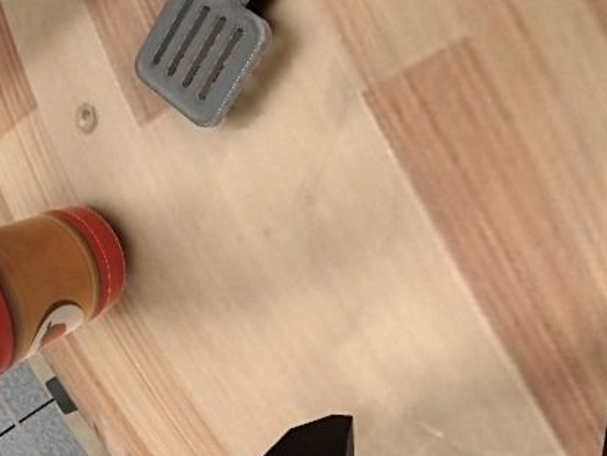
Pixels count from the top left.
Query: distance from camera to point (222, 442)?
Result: I'd say 0.173 m.
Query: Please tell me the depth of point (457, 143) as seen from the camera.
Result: About 0.134 m from the camera.
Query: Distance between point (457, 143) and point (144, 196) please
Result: That's roughly 0.089 m.
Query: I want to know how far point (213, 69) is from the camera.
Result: That's 0.136 m.
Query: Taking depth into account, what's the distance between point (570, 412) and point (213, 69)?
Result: 0.135 m
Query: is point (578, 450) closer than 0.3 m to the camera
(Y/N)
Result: Y.
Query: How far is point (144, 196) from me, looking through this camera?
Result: Maybe 0.160 m.
